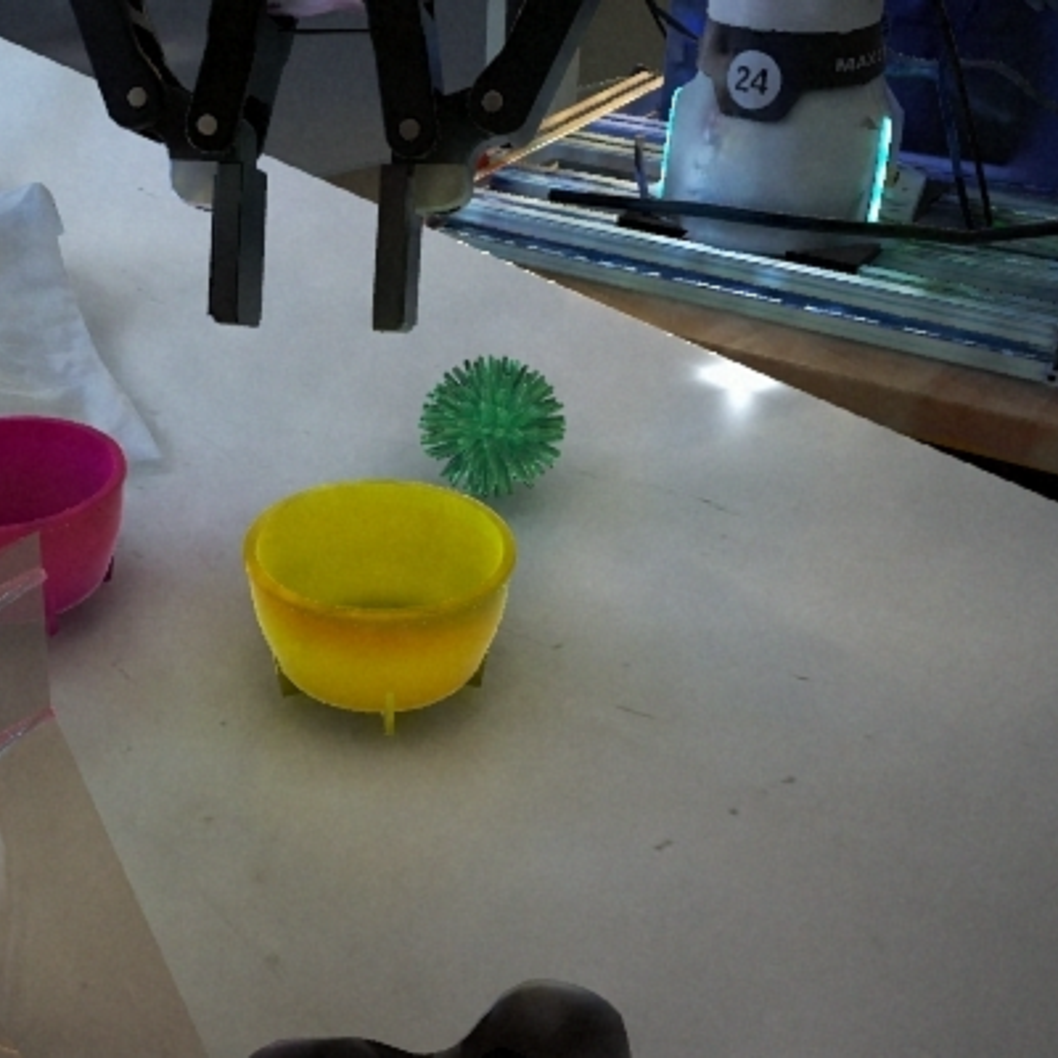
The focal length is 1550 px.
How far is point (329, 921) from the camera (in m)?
0.29
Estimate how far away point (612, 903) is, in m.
0.29
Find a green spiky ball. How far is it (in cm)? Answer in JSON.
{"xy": [485, 416], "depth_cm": 40.9}
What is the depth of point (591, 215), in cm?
110.3
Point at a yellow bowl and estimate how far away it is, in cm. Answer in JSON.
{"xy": [400, 569], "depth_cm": 36.8}
